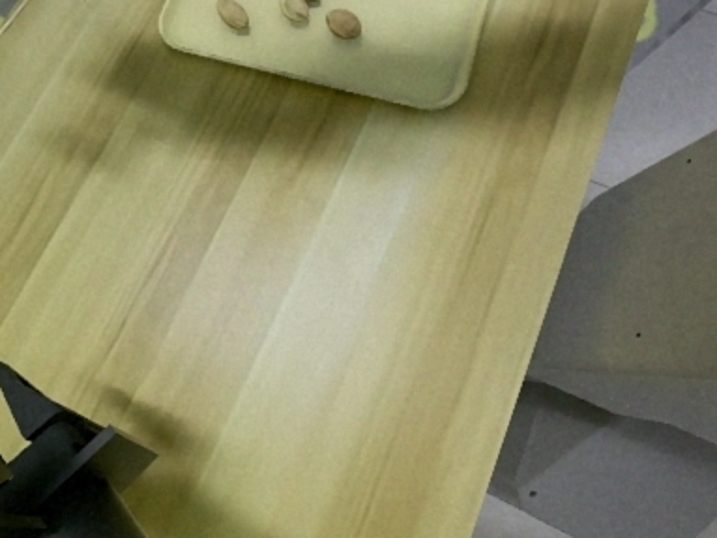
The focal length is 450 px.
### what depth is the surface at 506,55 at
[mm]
455

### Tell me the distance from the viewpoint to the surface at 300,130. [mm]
417

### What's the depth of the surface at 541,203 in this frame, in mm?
429

